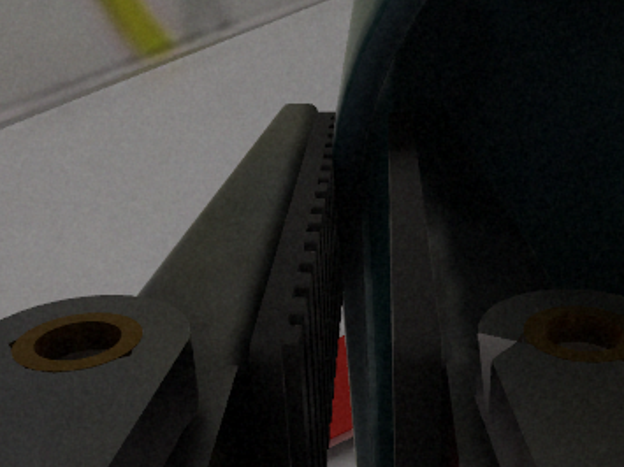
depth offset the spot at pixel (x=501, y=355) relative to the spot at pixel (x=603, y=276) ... -16.0 cm
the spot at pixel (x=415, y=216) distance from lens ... 7.3 cm
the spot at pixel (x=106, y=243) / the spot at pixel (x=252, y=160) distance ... 21.1 cm
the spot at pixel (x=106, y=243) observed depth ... 29.0 cm
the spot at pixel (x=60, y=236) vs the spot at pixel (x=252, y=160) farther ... the spot at pixel (x=60, y=236)
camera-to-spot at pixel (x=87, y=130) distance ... 30.7 cm
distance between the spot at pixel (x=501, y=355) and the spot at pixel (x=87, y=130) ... 28.3 cm
